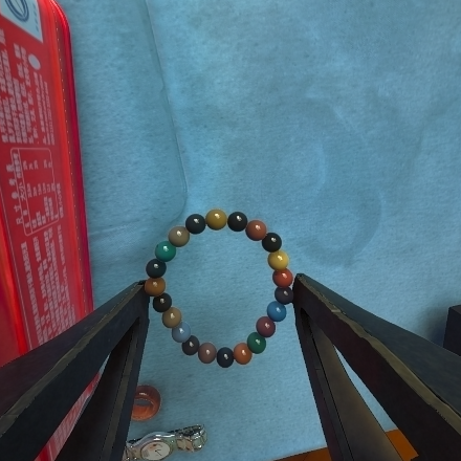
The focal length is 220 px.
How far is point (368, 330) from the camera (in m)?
0.05
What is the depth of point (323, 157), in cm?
13.7
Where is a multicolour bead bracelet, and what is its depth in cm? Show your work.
Position in the image: (209, 353)
Edge pixels: (178, 225), (265, 338)
Size in pixels = sqrt((265 - 178)^2 + (338 - 225)^2) = 143 px
Physical size: about 5.8 cm
Distance = focal length * physical size / size in pixels = 220 * 5.8 / 143 = 8.9 cm
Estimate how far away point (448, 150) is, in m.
0.14
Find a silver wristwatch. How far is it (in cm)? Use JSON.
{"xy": [150, 445], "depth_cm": 18.4}
